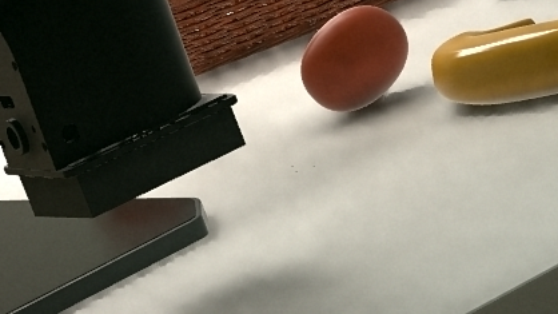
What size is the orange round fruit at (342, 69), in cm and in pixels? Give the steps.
Physical size ≈ 6.5 cm
Endpoints: (313, 99), (394, 18)
Apparent size = √((394 − 313)² + (99 − 18)²) = 115 px
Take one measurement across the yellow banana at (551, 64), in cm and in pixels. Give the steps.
Physical size ≈ 3.7 cm
Endpoints: (543, 22), (557, 93)
Apparent size = √((557 − 543)² + (93 − 22)²) = 72 px
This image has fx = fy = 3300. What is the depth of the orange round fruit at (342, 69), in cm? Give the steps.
Distance = focal length × physical size / apparent size = 3300 × 6.5 / 115 = 186.5 cm
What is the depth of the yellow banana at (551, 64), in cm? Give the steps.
Distance = focal length × physical size / apparent size = 3300 × 3.7 / 72 = 169.6 cm
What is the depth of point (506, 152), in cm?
161.2
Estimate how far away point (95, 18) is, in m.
1.526
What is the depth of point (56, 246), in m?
1.750
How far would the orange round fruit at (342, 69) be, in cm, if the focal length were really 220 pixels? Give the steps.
Distance = focal length × physical size / apparent size = 220 × 6.5 / 115 = 12.4 cm
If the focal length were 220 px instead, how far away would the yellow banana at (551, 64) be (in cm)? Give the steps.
Distance = focal length × physical size / apparent size = 220 × 3.7 / 72 = 11.3 cm
